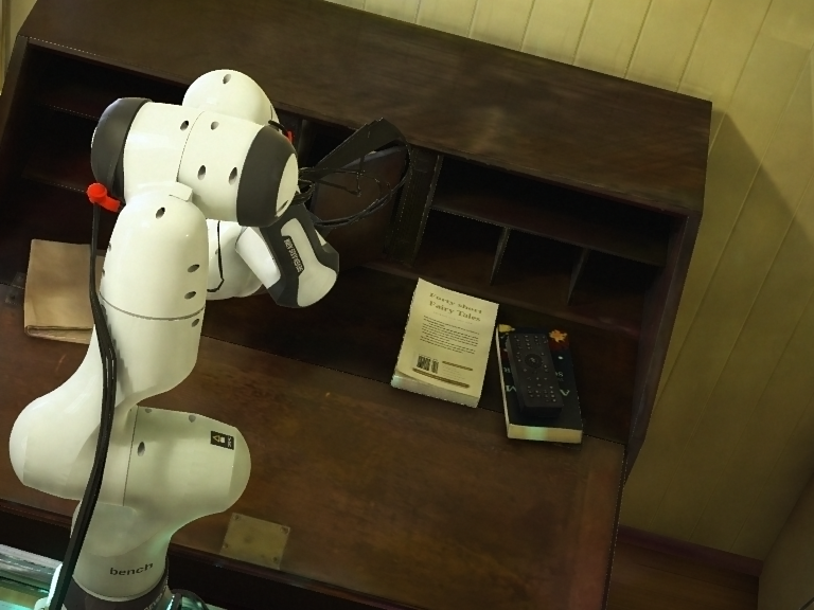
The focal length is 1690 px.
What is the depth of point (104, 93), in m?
2.525
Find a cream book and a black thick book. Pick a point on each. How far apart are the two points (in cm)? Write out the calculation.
Cream book: pixel (440, 329), depth ≈ 246.7 cm
Black thick book: pixel (520, 428), depth ≈ 236.2 cm
Offset in the image plane ≈ 17.5 cm
Depth offset = 246.7 - 236.2 = 10.5 cm
Straight-line distance = √(offset in the image plane² + depth offset²) = √(17.5² + 10.5²) = 20.4 cm
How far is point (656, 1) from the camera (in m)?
2.517
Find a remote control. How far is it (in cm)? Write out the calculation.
Location: (542, 388)
Edges: (514, 379), (555, 370)
Size in pixels = √((555 - 514)² + (379 - 370)²) = 42 px
Actual size ≈ 6.2 cm
Depth = focal length × actual size / size in pixels = 1690 × 6.2 / 42 = 249.5 cm
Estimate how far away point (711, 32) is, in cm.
253.7
